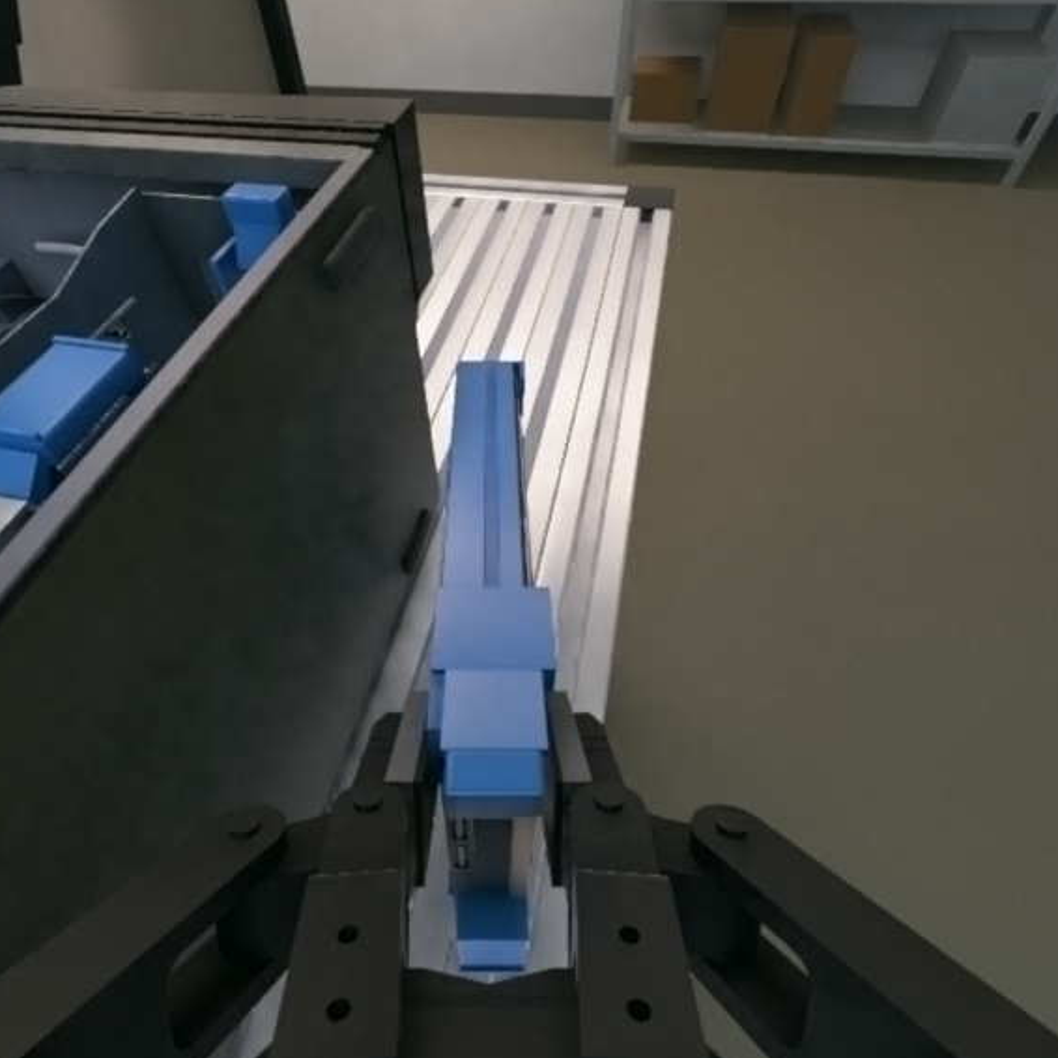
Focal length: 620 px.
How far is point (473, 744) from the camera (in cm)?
11.0
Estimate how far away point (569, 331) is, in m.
0.417
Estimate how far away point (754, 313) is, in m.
1.815
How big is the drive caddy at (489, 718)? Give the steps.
Real span ≈ 18.0 cm
Endpoints: (474, 973), (512, 361)
Apparent span = √((512 − 474)² + (973 − 361)²) = 613 px
